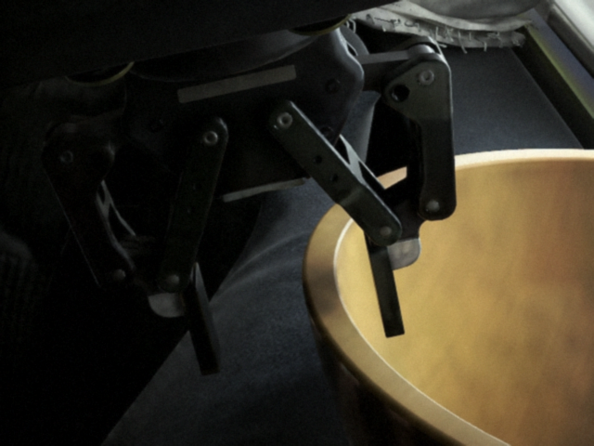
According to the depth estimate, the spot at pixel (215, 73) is 16.4 inches from the camera.
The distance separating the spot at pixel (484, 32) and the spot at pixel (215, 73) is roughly 34.9 inches.
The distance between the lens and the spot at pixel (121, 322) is 56.0 inches.
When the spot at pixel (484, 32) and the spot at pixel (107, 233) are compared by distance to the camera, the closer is the spot at pixel (107, 233).
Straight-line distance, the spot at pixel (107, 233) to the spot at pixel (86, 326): 38.1 inches.
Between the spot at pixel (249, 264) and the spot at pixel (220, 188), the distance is 16.6 inches.
